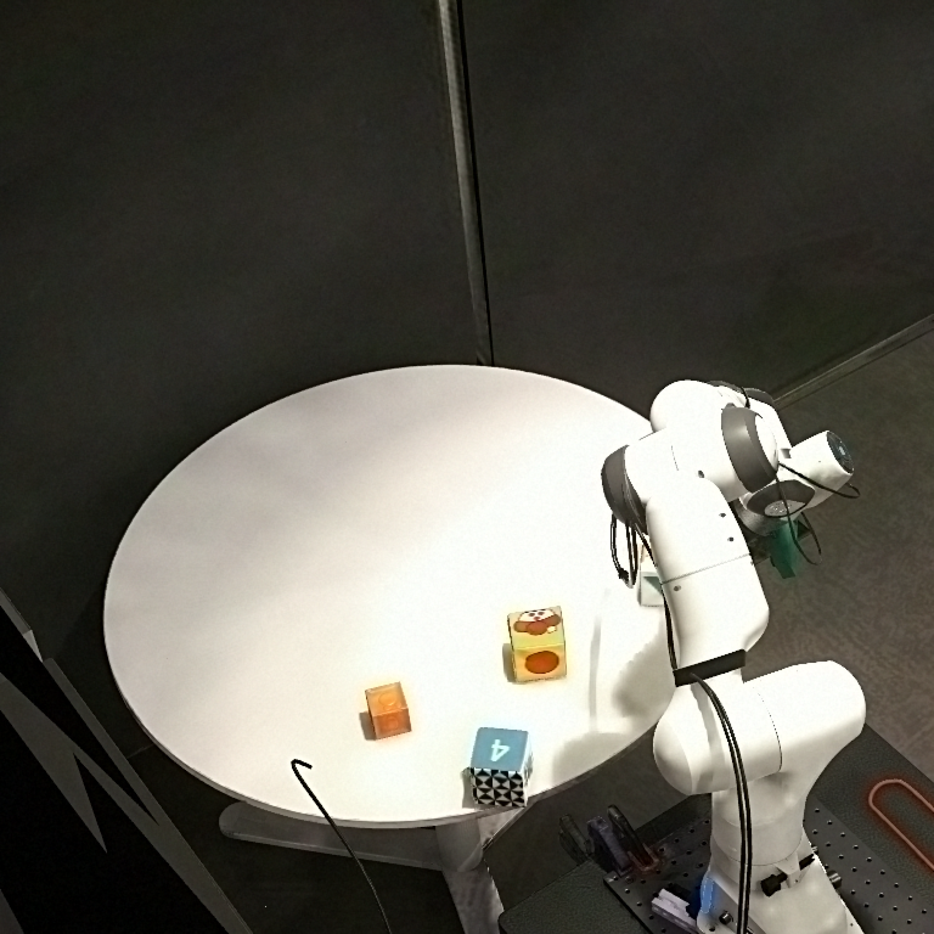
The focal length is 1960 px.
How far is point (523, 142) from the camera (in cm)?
356.1
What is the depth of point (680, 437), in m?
2.35
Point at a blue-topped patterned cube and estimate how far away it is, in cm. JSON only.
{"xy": [502, 757], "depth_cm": 270.2}
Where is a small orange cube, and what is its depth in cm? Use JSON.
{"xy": [395, 712], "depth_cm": 282.0}
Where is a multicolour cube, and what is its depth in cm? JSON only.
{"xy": [533, 636], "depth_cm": 286.6}
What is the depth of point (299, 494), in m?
3.25
